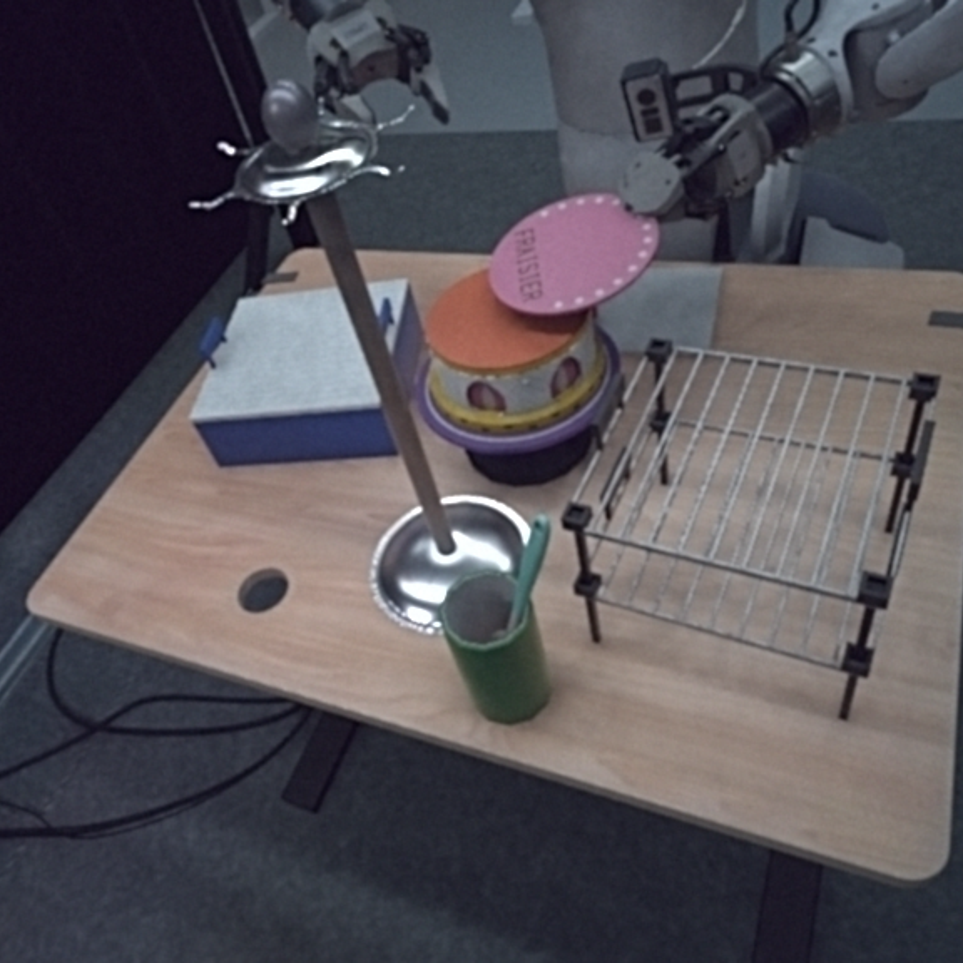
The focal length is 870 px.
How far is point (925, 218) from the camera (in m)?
1.840
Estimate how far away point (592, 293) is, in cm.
67.2
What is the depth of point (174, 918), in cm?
123.2
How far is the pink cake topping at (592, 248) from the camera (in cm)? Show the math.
True size ≈ 13.8 cm
Endpoints: (490, 283), (656, 227)
Size in the image = √((656 - 490)² + (283 - 227)²) = 175 px
Depth = focal length × true size / size in the image = 870 × 13.8 / 175 = 68.6 cm
